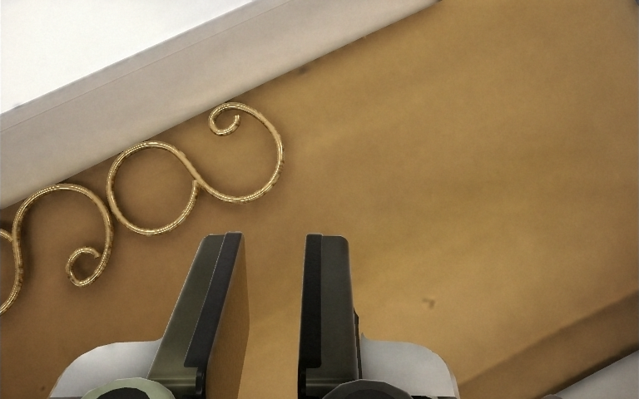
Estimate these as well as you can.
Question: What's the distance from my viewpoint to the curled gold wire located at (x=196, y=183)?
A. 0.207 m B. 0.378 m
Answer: A

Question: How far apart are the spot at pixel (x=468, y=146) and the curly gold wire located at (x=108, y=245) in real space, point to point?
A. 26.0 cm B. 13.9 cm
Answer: B

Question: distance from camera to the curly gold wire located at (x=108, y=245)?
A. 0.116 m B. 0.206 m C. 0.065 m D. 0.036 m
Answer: B

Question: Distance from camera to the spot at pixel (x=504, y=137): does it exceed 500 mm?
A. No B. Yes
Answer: A

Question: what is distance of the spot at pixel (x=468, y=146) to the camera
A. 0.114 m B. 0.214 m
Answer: B

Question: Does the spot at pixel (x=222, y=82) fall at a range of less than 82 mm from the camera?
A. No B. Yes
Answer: A

